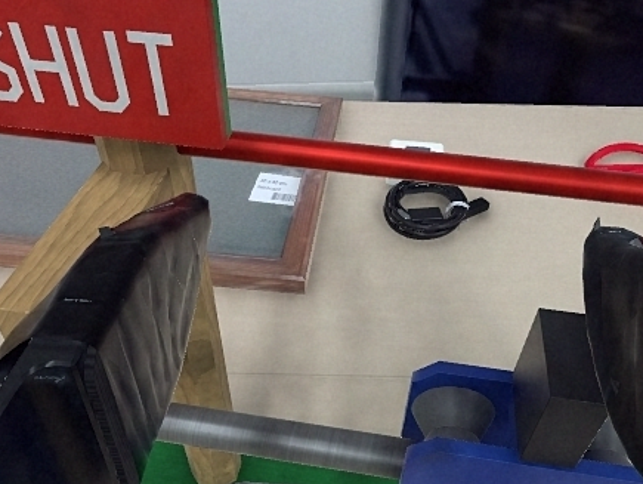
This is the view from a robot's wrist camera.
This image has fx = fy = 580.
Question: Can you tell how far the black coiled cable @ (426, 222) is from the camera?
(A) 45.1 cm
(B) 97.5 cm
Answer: A

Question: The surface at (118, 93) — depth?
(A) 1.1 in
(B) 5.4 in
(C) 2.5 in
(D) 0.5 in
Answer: B

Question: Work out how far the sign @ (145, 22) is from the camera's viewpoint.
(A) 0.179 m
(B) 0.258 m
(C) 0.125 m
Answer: C

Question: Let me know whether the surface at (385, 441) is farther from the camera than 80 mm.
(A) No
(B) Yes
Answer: B

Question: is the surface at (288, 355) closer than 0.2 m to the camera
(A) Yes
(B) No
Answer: B

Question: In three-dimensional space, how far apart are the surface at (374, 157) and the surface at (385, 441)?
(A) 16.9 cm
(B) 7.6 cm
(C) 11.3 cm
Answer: B

